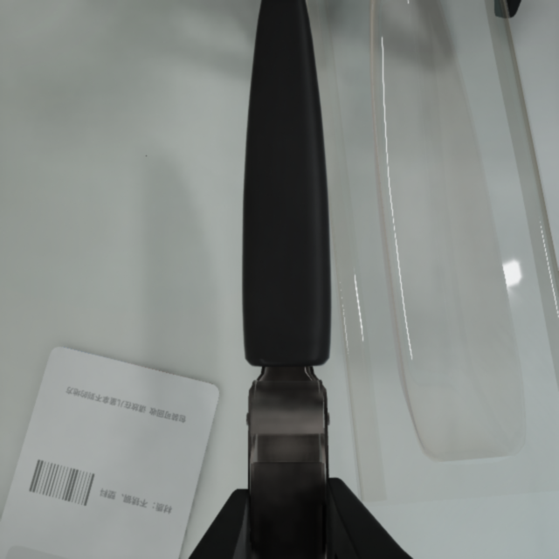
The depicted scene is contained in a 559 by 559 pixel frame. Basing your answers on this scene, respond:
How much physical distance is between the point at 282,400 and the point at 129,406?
0.100 meters

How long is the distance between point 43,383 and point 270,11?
0.516 feet

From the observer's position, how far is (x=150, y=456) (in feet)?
0.593

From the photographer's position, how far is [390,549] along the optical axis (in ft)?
0.229

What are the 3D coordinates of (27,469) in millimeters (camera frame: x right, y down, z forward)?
(-98, 74, 180)

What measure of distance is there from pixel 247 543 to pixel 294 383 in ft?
0.118

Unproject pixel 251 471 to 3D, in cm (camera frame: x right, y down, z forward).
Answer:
(-0.6, 4.2, 10.1)

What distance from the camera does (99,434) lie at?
7.16 inches

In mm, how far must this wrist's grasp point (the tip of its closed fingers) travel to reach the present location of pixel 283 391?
26

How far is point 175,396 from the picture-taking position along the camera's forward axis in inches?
7.22

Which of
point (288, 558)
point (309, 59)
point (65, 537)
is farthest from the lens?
point (65, 537)

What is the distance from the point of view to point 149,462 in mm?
180

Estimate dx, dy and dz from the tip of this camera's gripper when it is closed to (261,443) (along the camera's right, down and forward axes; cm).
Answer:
(-0.7, -0.7, 2.2)

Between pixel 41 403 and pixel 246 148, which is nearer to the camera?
pixel 246 148

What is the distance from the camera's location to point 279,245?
0.399ft

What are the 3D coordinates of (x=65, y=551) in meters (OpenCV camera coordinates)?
(-0.081, 0.104, 0.177)

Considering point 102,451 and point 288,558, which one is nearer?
point 288,558

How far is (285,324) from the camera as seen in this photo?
119mm

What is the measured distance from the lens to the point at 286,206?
0.399ft

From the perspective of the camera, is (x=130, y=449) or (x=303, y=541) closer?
(x=303, y=541)

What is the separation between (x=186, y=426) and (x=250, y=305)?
84 millimetres

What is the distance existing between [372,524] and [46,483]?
151 mm

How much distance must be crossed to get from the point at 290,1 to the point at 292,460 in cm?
12.1

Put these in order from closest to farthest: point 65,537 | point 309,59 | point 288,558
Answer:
1. point 288,558
2. point 309,59
3. point 65,537

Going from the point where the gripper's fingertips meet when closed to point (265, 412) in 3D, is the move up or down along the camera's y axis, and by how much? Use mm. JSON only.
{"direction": "up", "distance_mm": 22}

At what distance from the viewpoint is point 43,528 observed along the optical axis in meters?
0.178

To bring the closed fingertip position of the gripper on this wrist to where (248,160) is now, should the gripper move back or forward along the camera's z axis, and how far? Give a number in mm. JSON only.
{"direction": "forward", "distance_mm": 18}
